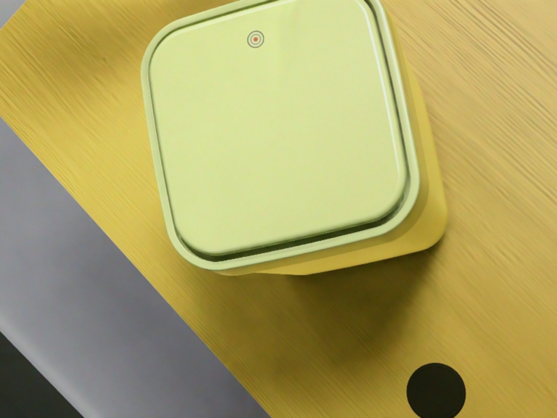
### From the camera's point of view, how much farther is the spot at x=104, y=163 than the spot at x=236, y=183?
Options: 35 centimeters | 71 centimeters
35 centimeters

### What's the depth to the yellow-green garbage bin near x=333, y=174?
Options: 162 centimeters | 86 centimeters | 24 centimeters | 46 centimeters
86 centimeters

### Estimate depth: the spot at x=424, y=188.
Options: 165 centimeters | 87 centimeters
87 centimeters

